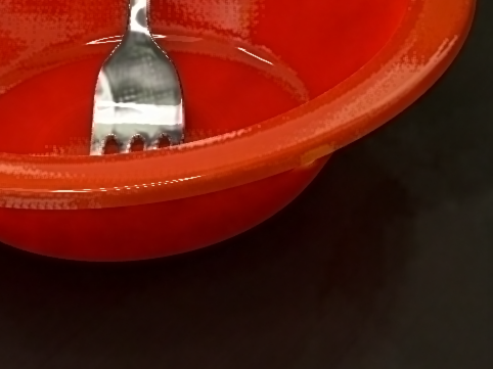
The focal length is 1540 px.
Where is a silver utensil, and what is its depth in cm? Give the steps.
Position in the image: (146, 94)
Opposite edges: (100, 69), (176, 69)
Span in the image = 176 − 100 = 76 px
Actual span ≈ 2.1 cm
Distance from the camera = focal length × actual span ÷ span in the image = 1540 × 2.1 ÷ 76 = 42.6 cm
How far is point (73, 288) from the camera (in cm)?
37.4
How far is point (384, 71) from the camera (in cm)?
34.0
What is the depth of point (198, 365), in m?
0.350
